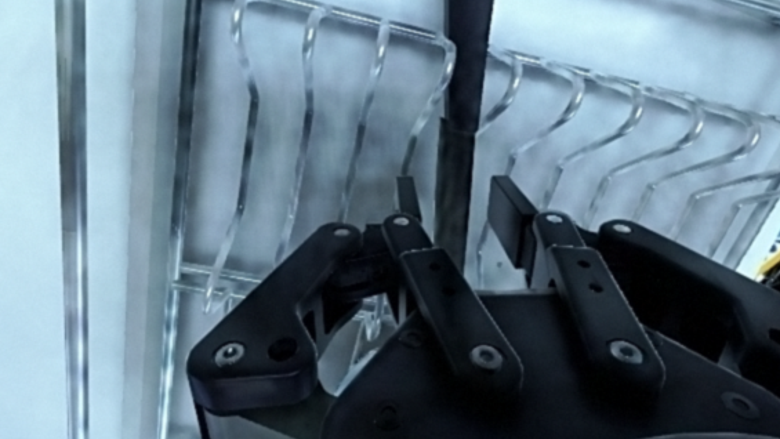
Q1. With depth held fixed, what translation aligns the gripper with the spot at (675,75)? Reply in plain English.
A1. Along its own axes, the gripper should go toward the spot at (675,75) by 12.0 cm to the right and 4.4 cm up.

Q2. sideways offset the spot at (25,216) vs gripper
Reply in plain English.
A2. The left/right gap between the gripper fingers and the spot at (25,216) measures 22.2 cm to the left.

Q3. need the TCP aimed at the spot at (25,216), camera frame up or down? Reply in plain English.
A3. As shown by the wrist cam, the gripper reaches the spot at (25,216) in aim by moving down.

